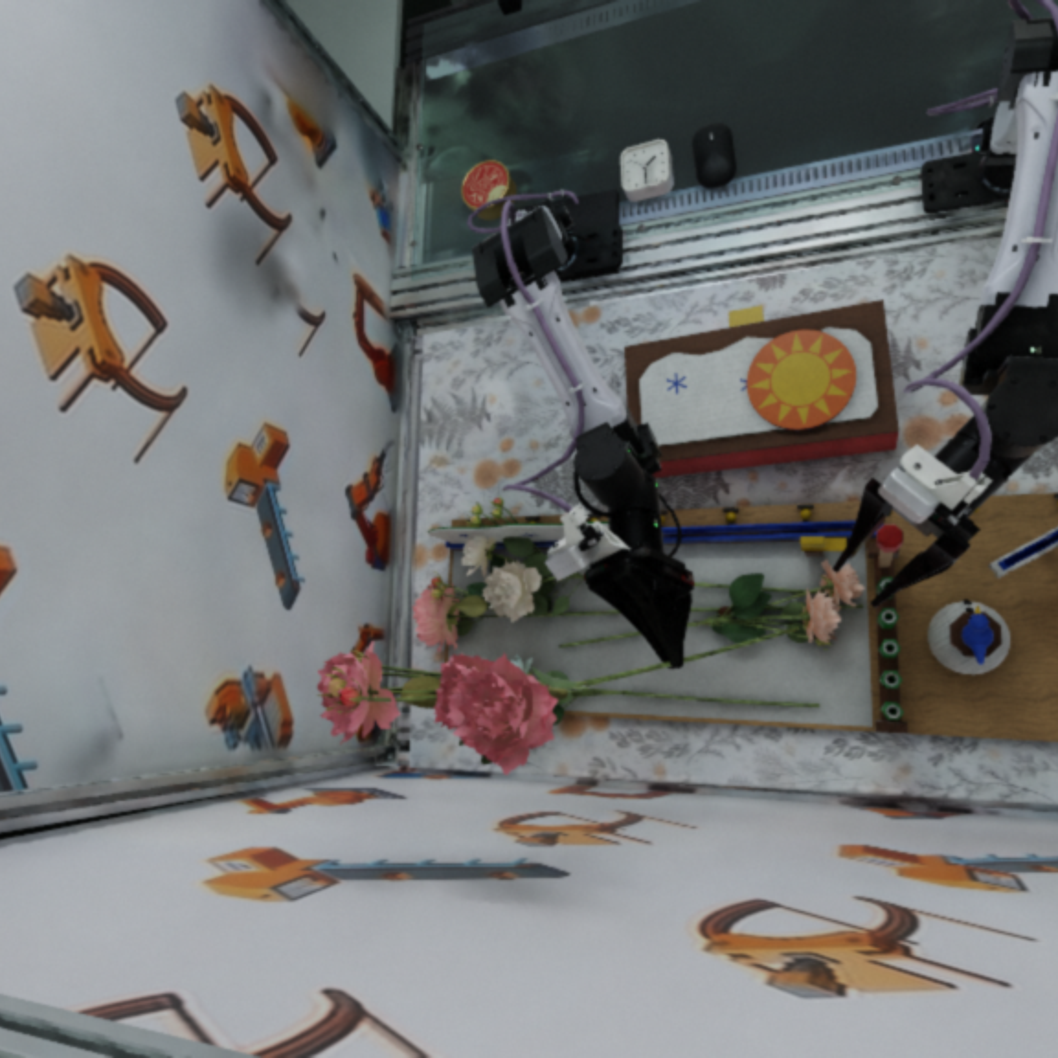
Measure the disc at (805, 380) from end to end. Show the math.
True size ≈ 12.8 cm
Edges: (747, 380), (855, 380)
Apparent size = 855 − 747 = 108 px
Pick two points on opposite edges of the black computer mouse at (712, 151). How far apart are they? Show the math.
True size ≈ 9.5 cm
Edges: (709, 125), (718, 187)
Apparent size = √((718 − 709)² + (187 − 125)²) = 63 px
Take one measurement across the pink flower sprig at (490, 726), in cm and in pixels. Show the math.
True size ≈ 7.3 cm
Edges: (488, 763), (495, 661)
Apparent size = √((495 − 488)² + (763 − 661)²) = 102 px
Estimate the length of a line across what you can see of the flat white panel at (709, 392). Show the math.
True size ≈ 11.7 cm
Edges: (704, 354), (715, 438)
Apparent size = √((715 − 704)² + (438 − 354)²) = 85 px
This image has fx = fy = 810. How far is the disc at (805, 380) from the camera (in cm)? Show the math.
Depth = focal length × true size ÷ apparent size = 810 × 12.8 ÷ 108 = 96.0 cm
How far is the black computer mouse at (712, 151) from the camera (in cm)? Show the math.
Depth = focal length × true size ÷ apparent size = 810 × 9.5 ÷ 63 = 122.1 cm
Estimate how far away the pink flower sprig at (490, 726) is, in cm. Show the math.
Depth = focal length × true size ÷ apparent size = 810 × 7.3 ÷ 102 = 58.0 cm
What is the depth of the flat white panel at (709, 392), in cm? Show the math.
Depth = focal length × true size ÷ apparent size = 810 × 11.7 ÷ 85 = 111.5 cm
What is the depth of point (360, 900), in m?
0.570
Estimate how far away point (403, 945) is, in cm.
48.2
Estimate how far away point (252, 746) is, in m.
1.038
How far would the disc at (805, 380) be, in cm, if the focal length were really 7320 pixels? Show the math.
Depth = focal length × true size ÷ apparent size = 7320 × 12.8 ÷ 108 = 867.6 cm
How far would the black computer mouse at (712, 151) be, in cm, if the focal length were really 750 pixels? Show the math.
Depth = focal length × true size ÷ apparent size = 750 × 9.5 ÷ 63 = 113.1 cm
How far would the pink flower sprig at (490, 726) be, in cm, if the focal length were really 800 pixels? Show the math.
Depth = focal length × true size ÷ apparent size = 800 × 7.3 ÷ 102 = 57.3 cm
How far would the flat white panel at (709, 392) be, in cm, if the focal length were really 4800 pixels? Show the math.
Depth = focal length × true size ÷ apparent size = 4800 × 11.7 ÷ 85 = 660.7 cm
